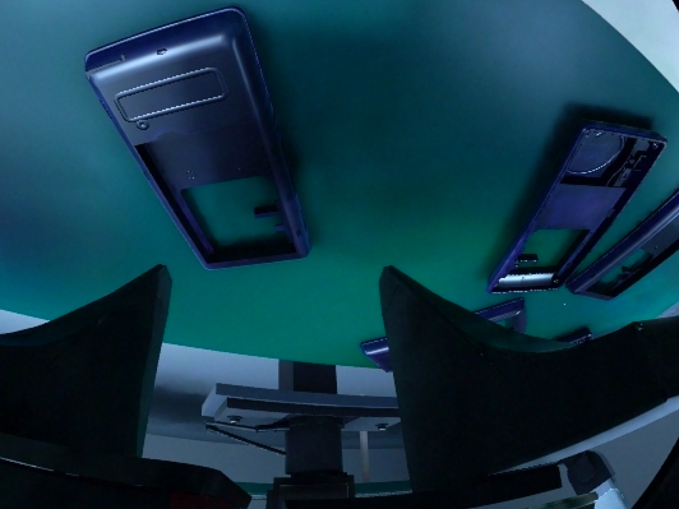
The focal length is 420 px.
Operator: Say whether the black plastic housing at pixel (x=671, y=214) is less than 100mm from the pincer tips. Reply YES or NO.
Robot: NO.
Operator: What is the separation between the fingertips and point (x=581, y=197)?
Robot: 148mm.
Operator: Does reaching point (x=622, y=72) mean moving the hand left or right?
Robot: Right.
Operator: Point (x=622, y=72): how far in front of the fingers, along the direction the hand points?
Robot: 42mm.
